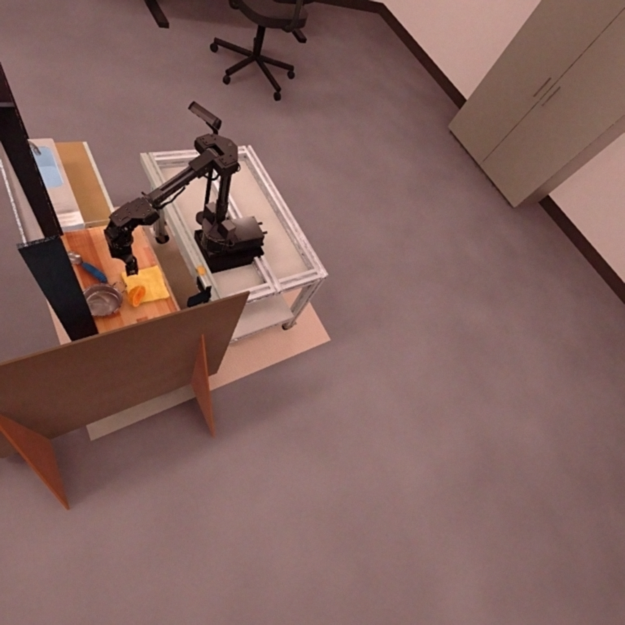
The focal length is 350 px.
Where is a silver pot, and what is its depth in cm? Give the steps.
Position in the image: (98, 301)
Opposite edges: (104, 283), (107, 318)
Size in the image = √((107 − 104)² + (318 − 283)²) = 35 px
Real size ≈ 9.8 cm
Depth = focal length × real size / size in the image = 350 × 9.8 / 35 = 98.0 cm
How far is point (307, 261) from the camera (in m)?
1.30
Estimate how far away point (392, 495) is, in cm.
150.0
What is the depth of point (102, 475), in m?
1.19
